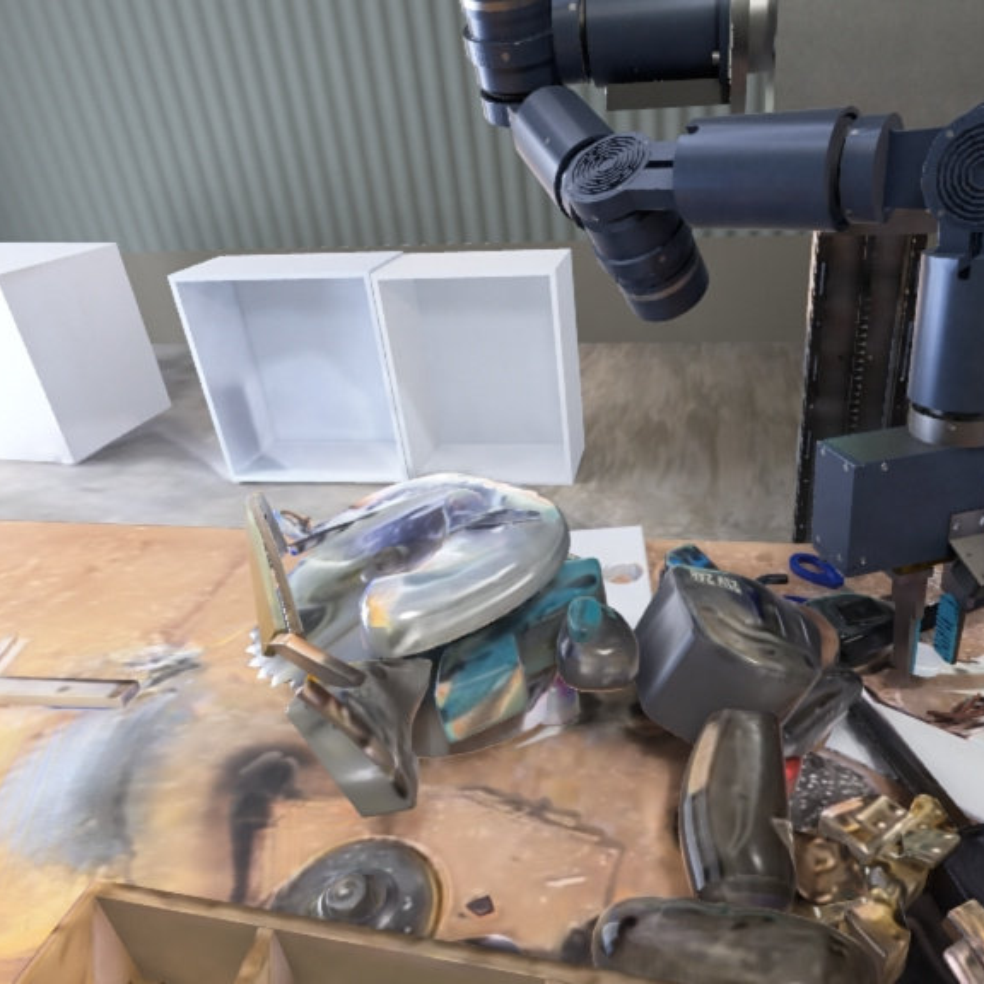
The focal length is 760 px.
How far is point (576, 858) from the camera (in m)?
0.445
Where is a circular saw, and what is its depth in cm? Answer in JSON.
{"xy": [380, 646], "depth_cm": 38.3}
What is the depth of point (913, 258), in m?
0.977
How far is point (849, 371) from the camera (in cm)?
109.4
